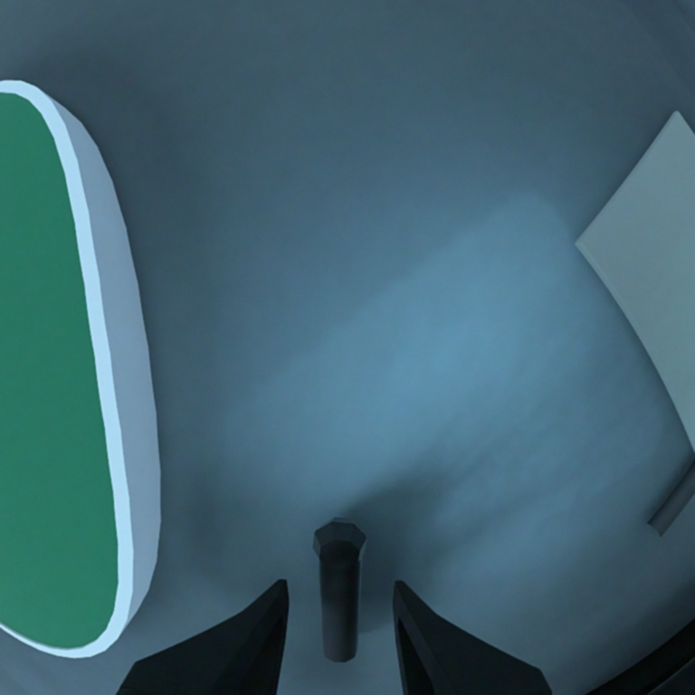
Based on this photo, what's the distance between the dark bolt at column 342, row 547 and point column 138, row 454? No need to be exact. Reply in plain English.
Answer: Point column 138, row 454 lies at a distance from the dark bolt at column 342, row 547 of about 8 cm.
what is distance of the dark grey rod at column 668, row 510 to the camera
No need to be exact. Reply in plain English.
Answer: The dark grey rod at column 668, row 510 has a depth from the camera of 11 cm.
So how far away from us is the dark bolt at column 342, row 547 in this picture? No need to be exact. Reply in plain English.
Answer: The dark bolt at column 342, row 547 lies at roughly 10 cm from the camera.
